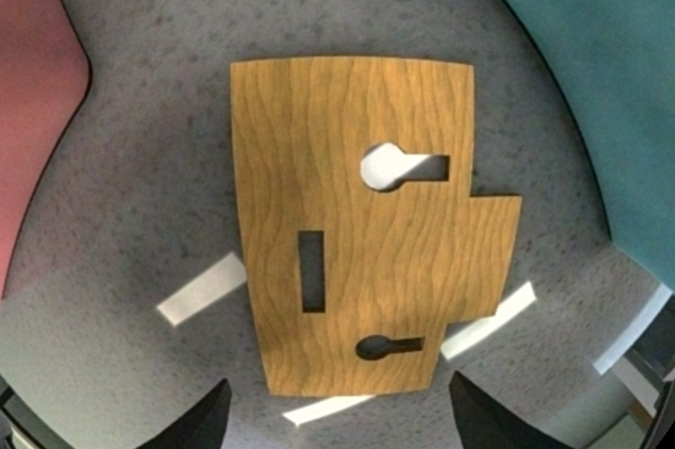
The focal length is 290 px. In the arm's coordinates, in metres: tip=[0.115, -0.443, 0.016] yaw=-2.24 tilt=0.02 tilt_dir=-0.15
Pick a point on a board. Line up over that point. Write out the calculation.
Board: pixel (308, 166)
Where the gripper would land: (340, 370)
Offset right in the picture: about -0.010 m
Offset up in the picture: about 0.081 m
Picture right, in the arm's axes = (cos(yaw), sin(yaw)) = (cos(-2.24), sin(-2.24)) = (-0.620, -0.784)
Picture up, in the arm's axes = (-sin(yaw), cos(yaw)) = (0.784, -0.620)
Move = offset right * picture right + offset up * picture up = -0.010 * (-0.620, -0.784) + 0.081 * (0.784, -0.620) = (0.070, -0.042) m
New position = tip + move = (0.115, -0.443) + (0.070, -0.042) = (0.185, -0.485) m
Length of the move = sqrt(0.070^2 + (-0.042)^2) = 0.082 m
Lined up already (within 0.02 m)? 0.082 >= 0.02, so no
